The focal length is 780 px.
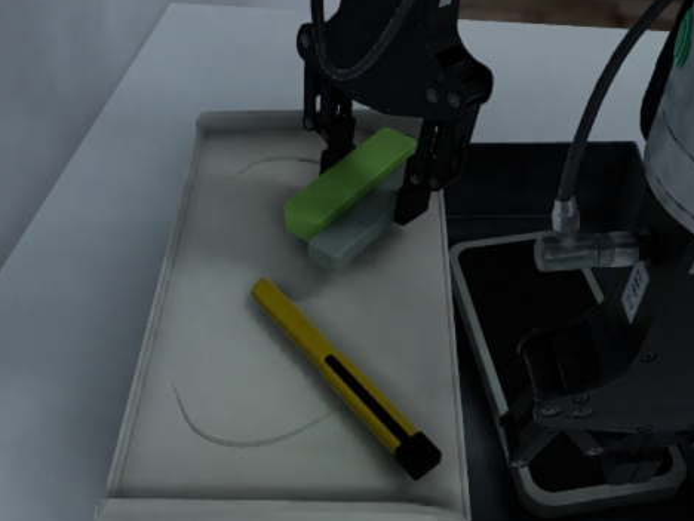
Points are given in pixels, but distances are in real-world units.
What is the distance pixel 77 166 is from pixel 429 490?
35.9 centimetres

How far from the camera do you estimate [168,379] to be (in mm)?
327

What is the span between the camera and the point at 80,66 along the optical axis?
54.6 centimetres

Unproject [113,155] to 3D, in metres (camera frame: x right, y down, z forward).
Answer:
(-0.165, -0.074, 0.544)

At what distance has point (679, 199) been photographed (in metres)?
0.17

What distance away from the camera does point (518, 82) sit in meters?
0.58

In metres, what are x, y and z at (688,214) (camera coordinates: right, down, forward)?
(0.074, -0.010, 0.168)

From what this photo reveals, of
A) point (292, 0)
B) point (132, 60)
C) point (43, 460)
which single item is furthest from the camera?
point (292, 0)

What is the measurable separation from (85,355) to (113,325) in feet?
0.08

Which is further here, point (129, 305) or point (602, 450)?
point (129, 305)

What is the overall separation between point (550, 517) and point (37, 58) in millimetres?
403

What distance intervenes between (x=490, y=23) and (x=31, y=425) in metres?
0.47

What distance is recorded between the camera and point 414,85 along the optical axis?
323mm

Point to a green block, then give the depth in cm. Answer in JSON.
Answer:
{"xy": [352, 184], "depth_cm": 36.6}

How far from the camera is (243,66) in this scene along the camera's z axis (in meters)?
0.61

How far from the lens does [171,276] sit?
366mm

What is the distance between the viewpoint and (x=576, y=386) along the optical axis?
22.9 centimetres

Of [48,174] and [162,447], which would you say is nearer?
[162,447]
